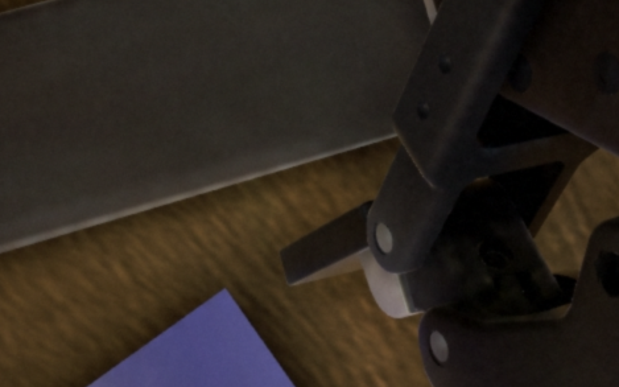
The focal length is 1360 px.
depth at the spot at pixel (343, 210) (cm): 27.1
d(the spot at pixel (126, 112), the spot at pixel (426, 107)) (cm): 8.8
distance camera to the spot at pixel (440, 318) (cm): 19.7
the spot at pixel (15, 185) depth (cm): 25.3
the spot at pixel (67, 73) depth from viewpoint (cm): 25.7
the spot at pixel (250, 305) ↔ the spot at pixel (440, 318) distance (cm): 7.9
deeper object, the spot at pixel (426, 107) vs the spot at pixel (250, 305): spot at pixel (250, 305)
